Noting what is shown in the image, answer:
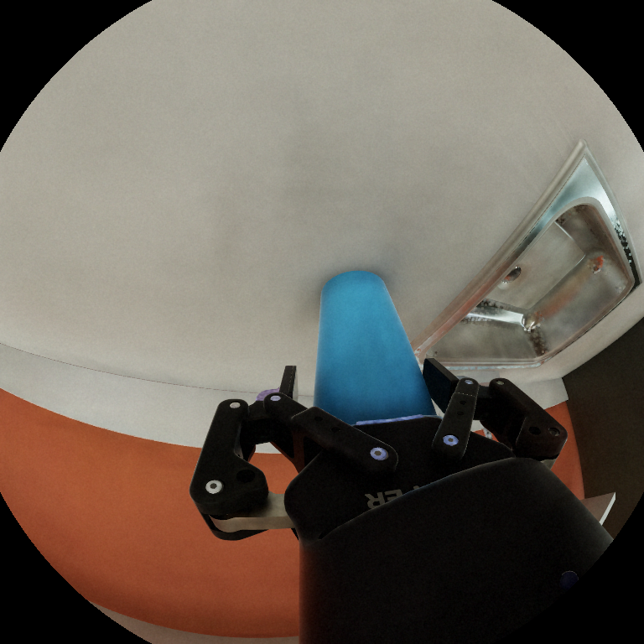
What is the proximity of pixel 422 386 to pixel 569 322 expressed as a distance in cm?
55.2

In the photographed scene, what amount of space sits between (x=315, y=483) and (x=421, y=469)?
3.4 cm

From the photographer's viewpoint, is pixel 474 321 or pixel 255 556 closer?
pixel 255 556

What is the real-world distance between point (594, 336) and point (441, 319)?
1.978ft

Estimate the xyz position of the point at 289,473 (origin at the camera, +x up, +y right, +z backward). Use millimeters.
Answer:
(-252, -54, -363)

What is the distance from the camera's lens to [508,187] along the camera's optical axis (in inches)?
4.77

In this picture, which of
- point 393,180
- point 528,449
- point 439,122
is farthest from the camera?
point 393,180

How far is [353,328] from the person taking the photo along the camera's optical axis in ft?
0.503

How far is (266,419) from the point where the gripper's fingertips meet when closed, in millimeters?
85

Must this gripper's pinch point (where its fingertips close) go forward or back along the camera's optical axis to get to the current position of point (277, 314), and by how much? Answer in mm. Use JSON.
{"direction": "forward", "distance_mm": 59}

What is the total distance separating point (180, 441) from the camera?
32.8cm

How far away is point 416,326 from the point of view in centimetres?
26.2

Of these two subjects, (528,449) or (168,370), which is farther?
(168,370)

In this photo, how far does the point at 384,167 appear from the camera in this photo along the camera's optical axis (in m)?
0.119

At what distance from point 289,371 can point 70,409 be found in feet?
1.578

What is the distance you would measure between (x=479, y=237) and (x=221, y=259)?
0.643ft

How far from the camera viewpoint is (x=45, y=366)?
285mm

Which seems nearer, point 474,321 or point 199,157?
point 199,157

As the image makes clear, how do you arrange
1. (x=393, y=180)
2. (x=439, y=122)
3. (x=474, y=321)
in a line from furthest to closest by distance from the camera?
(x=474, y=321) → (x=393, y=180) → (x=439, y=122)

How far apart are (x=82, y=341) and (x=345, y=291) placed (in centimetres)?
37.9

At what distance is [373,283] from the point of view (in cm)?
18.2

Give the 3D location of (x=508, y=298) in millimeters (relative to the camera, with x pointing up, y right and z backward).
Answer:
(49, 382, -414)

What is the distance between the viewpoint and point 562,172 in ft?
0.321

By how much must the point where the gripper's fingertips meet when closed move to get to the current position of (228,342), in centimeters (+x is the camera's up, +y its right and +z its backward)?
(0.9, -13.0, -9.6)

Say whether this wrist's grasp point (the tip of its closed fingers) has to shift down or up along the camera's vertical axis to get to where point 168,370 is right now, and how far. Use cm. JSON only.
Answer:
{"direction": "down", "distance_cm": 4.2}

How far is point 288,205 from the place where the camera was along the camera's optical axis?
0.454 feet

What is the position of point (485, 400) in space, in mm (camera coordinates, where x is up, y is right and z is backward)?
(-40, 84, -106)
